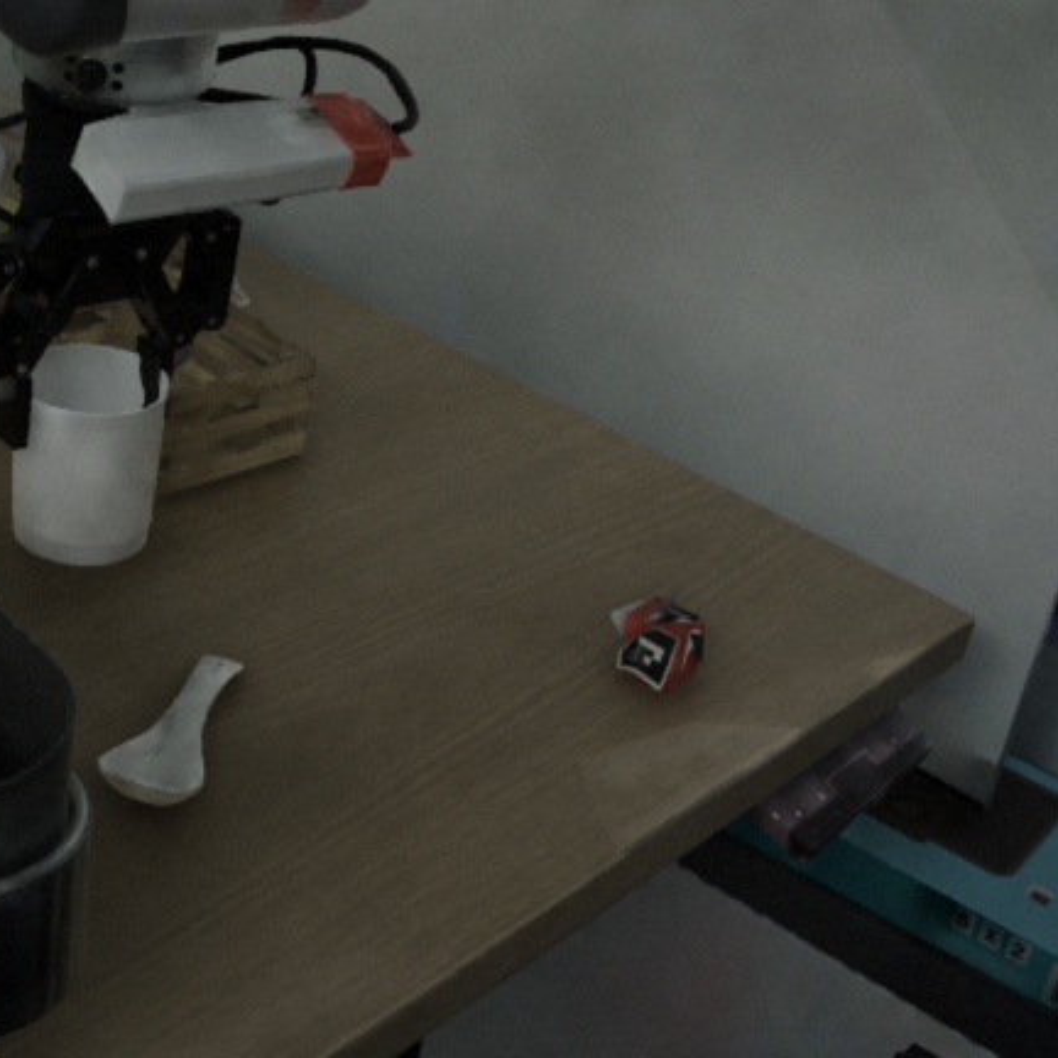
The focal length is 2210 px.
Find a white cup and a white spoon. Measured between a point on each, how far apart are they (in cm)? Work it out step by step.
White cup: pixel (64, 464), depth ≈ 100.7 cm
White spoon: pixel (153, 760), depth ≈ 94.7 cm
Offset across the image ≈ 13.8 cm
Depth offset = 100.7 - 94.7 = 6.0 cm
Distance = √(offset across the image² + depth offset²) = √(13.8² + 6.0²) = 15.0 cm
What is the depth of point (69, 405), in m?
1.066
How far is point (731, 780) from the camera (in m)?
1.007
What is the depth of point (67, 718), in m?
0.715
